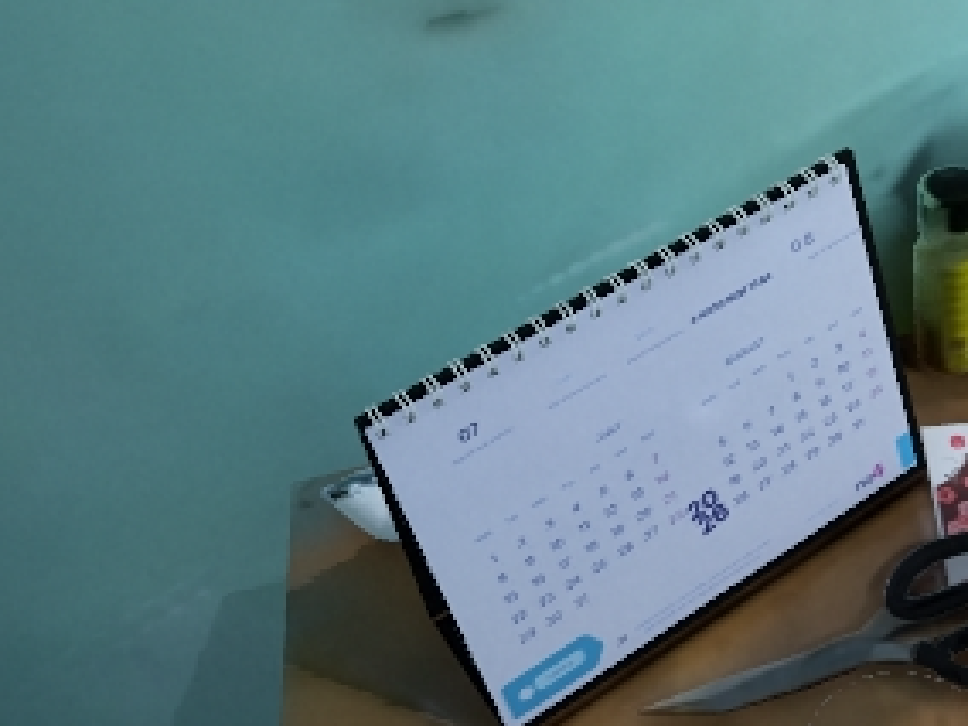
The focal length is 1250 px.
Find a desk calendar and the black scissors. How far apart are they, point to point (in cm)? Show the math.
Desk calendar: at (584, 543), depth: about 55.6 cm
Black scissors: at (894, 645), depth: about 56.1 cm
Gap in the image plane: about 14.8 cm
Depth gap = 56.1 - 55.6 = 0.5 cm
Total distance = sqrt(gap in the image plane^2 + depth gap^2) = sqrt(14.8^2 + 0.5^2) = 14.8 cm
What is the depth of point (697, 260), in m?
0.54
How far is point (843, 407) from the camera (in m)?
0.60
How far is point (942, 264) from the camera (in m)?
0.63
